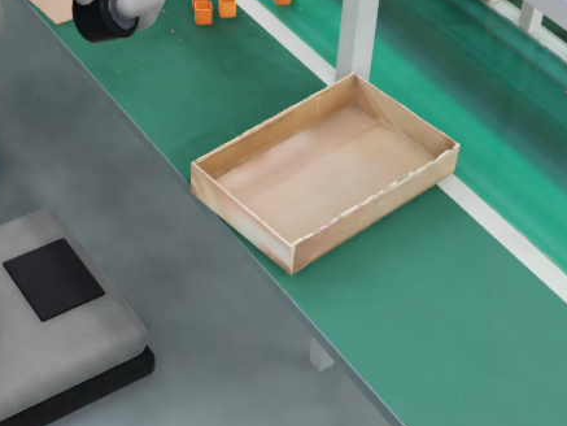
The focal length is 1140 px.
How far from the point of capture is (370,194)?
188.4cm

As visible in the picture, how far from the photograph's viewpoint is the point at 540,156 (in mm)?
1990

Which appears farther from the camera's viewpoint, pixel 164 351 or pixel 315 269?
pixel 164 351

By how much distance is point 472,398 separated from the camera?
1.596m

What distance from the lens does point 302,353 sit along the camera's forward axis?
103.75 inches

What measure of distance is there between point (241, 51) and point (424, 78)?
0.351 metres

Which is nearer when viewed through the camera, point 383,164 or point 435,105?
point 383,164

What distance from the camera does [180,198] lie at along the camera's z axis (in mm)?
2995

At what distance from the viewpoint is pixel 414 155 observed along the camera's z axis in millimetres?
1960

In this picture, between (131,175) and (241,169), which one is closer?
(241,169)

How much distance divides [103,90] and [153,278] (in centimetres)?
81.3

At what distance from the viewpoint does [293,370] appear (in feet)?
8.526

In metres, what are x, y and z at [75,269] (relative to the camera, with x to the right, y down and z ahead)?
(-0.455, 0.124, 2.521)

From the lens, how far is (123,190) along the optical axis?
3.008 m

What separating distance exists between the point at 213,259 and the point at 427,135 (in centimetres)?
102.9

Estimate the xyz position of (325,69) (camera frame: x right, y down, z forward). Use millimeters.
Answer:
(78, -269, 2134)

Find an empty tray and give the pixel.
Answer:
(341, 166)

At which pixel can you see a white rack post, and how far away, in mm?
(360, 5), 1917 mm

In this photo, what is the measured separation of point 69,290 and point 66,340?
0.135 metres
